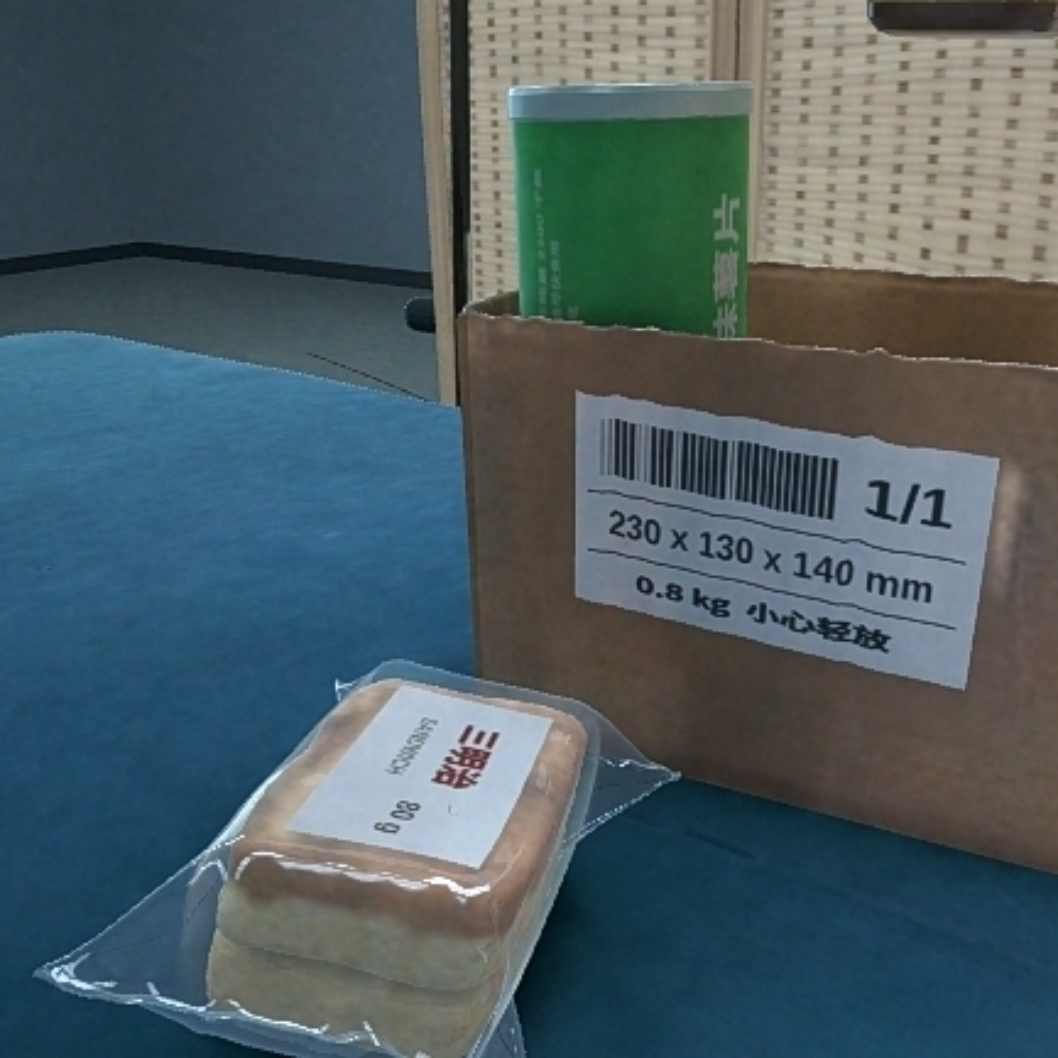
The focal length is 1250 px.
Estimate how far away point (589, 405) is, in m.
0.37
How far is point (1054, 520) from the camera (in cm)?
31.7
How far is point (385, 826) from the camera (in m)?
0.27
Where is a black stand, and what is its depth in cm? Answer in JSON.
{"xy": [461, 37], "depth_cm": 134.8}
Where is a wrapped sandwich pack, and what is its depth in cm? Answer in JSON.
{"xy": [397, 860], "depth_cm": 26.1}
